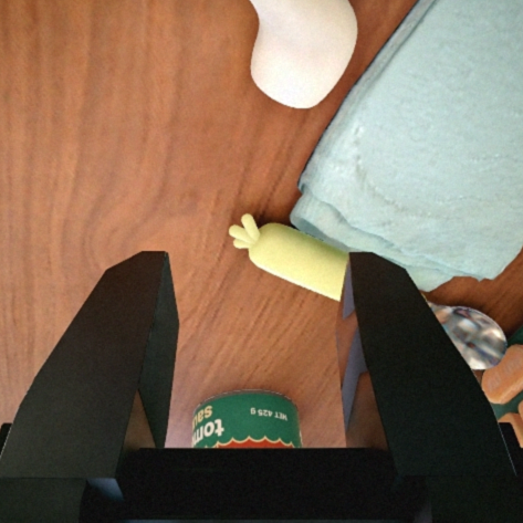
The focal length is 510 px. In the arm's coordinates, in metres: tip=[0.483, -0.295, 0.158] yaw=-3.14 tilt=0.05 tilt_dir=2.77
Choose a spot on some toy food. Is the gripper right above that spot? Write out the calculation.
Toy food: pixel (307, 43)
Spot straight below the gripper: (243, 99)
Error right in the picture ≈ 0.016 m
Error up in the picture ≈ 0.028 m
Picture right, in the arm's axes = (cos(yaw), sin(yaw)) = (cos(-3.14), sin(-3.14)) = (-1.000, -0.002)
Picture up, in the arm's axes = (-sin(yaw), cos(yaw)) = (0.002, -1.000)
Move = error right × picture right + error up × picture up = 0.016 × (-1.000, -0.002) + 0.028 × (0.002, -1.000) = (-0.016, -0.028) m
Goal = tip + move = (0.483, -0.295) + (-0.016, -0.028) = (0.467, -0.323) m
Length of the move = √((-0.016)² + (-0.028)²) = 0.032 m
Lined up (within 0.02 m)? 0.032 ≥ 0.02, so no
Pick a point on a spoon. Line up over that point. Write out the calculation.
Spoon: pixel (312, 262)
Spot straight below the gripper: (243, 99)
Error right in the picture ≈ 0.026 m
Error up in the picture ≈ -0.062 m
Picture right, in the arm's axes = (cos(yaw), sin(yaw)) = (cos(-3.14), sin(-3.14)) = (-1.000, -0.002)
Picture up, in the arm's axes = (-sin(yaw), cos(yaw)) = (0.002, -1.000)
Move = error right × picture right + error up × picture up = 0.026 × (-1.000, -0.002) + (-0.062) × (0.002, -1.000) = (-0.026, 0.062) m
Goal = tip + move = (0.483, -0.295) + (-0.026, 0.062) = (0.457, -0.233) m
Length of the move = √((-0.026)² + 0.062²) = 0.067 m
Already lined up (within 0.02 m)? 0.067 ≥ 0.02, so no
